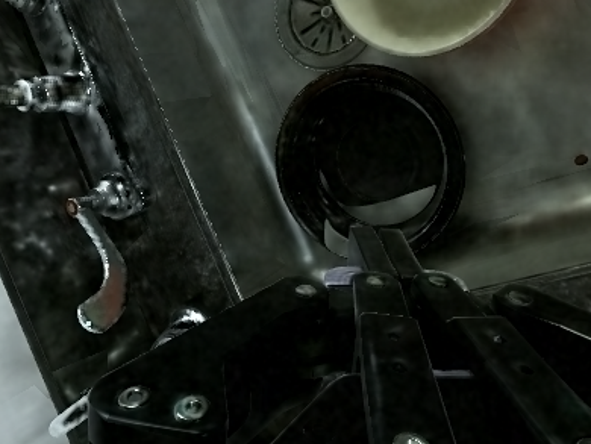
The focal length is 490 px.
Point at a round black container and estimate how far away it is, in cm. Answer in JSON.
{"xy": [372, 143], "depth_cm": 48.3}
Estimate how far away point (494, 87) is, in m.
0.423
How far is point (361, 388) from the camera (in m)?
0.087
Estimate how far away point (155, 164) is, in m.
0.437
